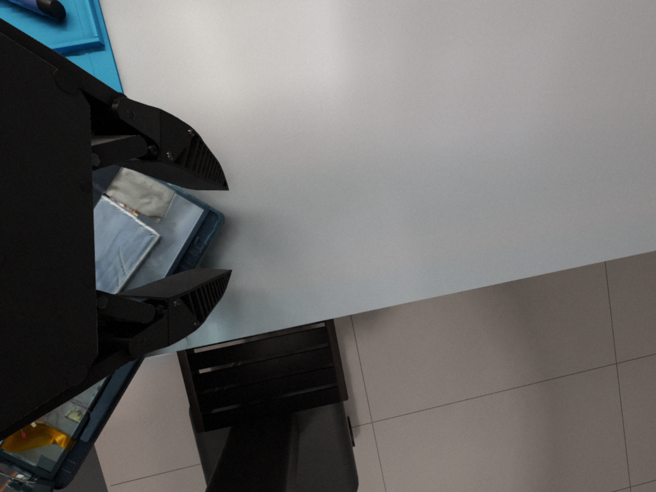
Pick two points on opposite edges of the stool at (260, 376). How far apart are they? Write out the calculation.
Real size: about 34.8 cm
Edge pixels: (186, 392), (341, 360)
Size in pixels = sqrt((341 - 186)^2 + (392 - 360)^2) = 158 px
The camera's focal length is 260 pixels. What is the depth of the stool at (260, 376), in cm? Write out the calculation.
Depth = focal length * real size / size in pixels = 260 * 34.8 / 158 = 57.3 cm
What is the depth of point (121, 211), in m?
0.174
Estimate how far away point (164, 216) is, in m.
0.179
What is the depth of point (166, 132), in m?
0.111
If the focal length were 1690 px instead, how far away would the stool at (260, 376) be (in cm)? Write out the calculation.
Depth = focal length * real size / size in pixels = 1690 * 34.8 / 158 = 372.2 cm
